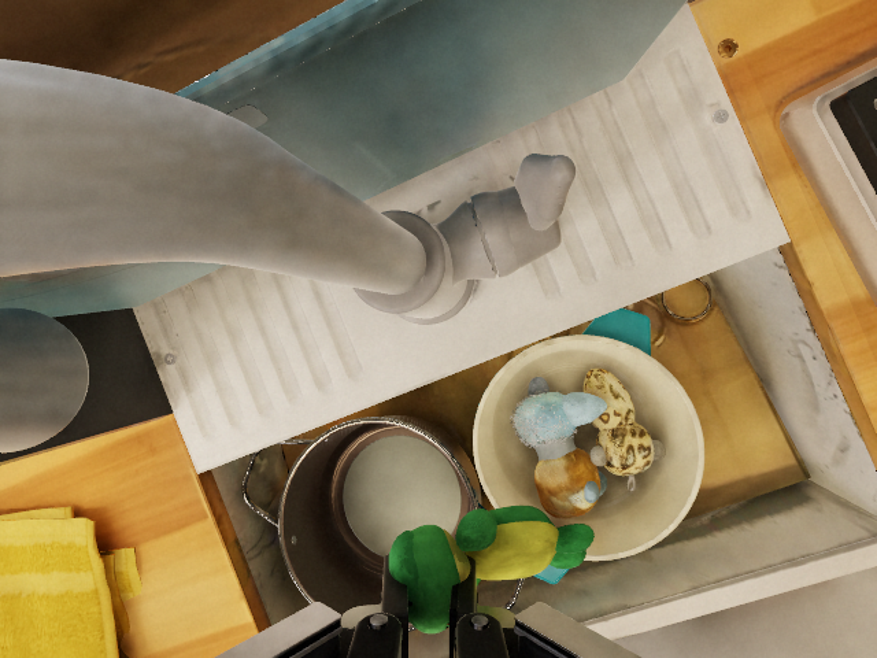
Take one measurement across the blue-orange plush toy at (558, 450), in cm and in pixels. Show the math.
Actual size ≈ 7.6 cm
Endpoints: (558, 392), (558, 518)
Apparent size = 518 − 392 = 126 px
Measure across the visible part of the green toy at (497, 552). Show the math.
Actual size ≈ 6.1 cm
Endpoints: (407, 587), (575, 523)
Apparent size = √((575 − 407)² + (587 − 523)²) = 180 px
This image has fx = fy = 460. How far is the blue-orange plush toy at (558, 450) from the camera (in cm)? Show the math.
Distance from the camera = focal length × actual size ÷ apparent size = 460 × 7.6 ÷ 126 = 27.7 cm
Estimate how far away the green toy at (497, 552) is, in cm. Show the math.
Distance from the camera = focal length × actual size ÷ apparent size = 460 × 6.1 ÷ 180 = 15.6 cm
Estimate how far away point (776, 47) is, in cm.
21.0
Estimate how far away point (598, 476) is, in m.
0.282
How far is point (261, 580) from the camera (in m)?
0.274
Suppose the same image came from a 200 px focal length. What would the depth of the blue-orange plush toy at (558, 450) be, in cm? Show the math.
Distance from the camera = focal length × actual size ÷ apparent size = 200 × 7.6 ÷ 126 = 12.1 cm
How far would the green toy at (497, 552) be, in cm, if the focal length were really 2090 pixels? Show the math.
Distance from the camera = focal length × actual size ÷ apparent size = 2090 × 6.1 ÷ 180 = 70.8 cm
